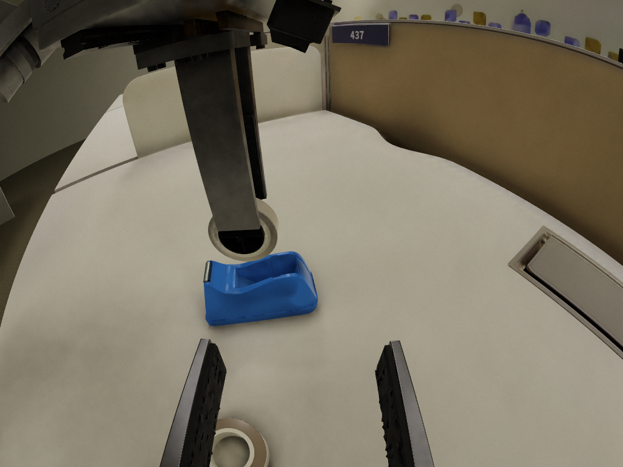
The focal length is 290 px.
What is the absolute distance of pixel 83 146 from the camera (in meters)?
0.845

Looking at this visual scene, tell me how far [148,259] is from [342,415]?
286 millimetres

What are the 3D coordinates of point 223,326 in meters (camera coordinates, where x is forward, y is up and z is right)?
(0.250, -0.085, -0.081)

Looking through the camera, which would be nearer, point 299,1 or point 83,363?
point 299,1

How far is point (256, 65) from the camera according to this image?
0.658 m

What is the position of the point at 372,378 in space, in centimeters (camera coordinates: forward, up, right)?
(20.4, -11.3, 4.8)

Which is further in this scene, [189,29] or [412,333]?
[412,333]

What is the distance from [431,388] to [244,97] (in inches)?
9.29

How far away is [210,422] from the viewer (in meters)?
0.087

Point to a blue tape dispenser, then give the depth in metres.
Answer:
[267,298], 0.243 metres

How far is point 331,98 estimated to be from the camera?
812mm

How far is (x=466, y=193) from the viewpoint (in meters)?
0.418

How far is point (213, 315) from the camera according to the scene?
0.243 meters

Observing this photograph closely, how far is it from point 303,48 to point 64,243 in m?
0.490

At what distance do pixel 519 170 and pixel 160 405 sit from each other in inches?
23.16

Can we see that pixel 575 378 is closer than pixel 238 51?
No

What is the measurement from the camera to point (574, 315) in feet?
0.709

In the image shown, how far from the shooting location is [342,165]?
50.3 centimetres
